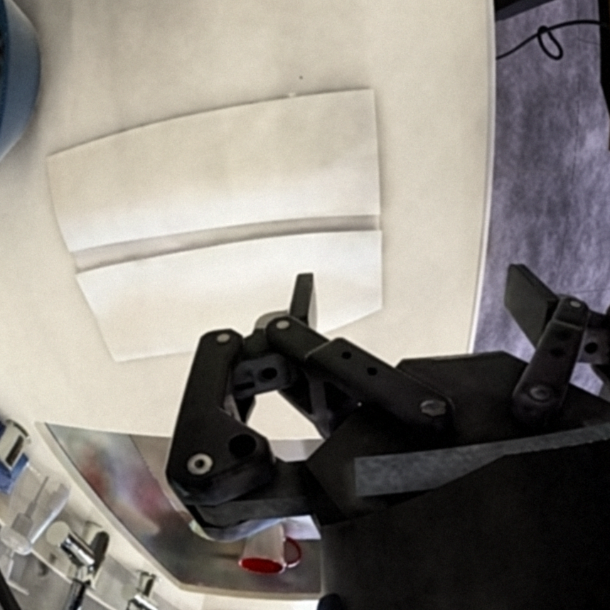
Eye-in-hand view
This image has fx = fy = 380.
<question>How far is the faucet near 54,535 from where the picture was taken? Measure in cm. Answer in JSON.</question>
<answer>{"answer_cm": 41.4}</answer>
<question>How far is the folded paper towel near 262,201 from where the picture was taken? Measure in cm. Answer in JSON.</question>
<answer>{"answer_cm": 23.0}</answer>
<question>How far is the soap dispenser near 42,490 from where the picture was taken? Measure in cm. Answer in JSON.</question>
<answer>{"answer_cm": 39.7}</answer>
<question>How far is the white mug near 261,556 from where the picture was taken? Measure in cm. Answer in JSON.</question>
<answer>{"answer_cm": 63.3}</answer>
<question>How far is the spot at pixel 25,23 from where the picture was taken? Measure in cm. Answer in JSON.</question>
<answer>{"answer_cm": 15.3}</answer>
